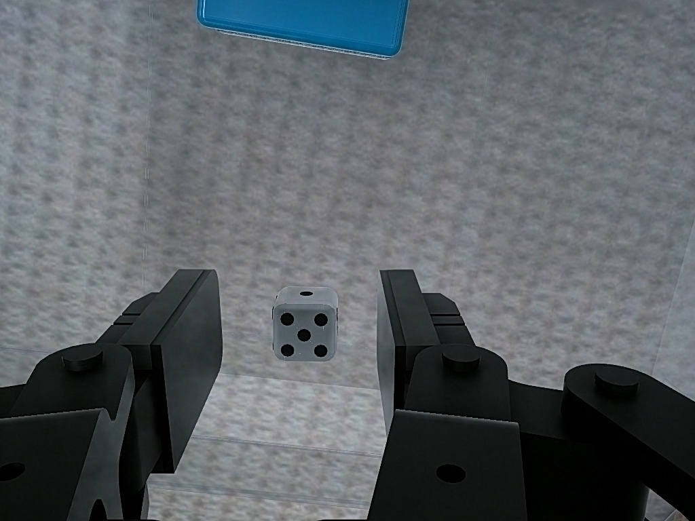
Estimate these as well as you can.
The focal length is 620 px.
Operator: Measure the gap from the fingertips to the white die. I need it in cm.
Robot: 2.4 centimetres.
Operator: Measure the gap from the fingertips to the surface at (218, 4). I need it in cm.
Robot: 6.4 centimetres.
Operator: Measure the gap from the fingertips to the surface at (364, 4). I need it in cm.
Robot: 6.3 centimetres.
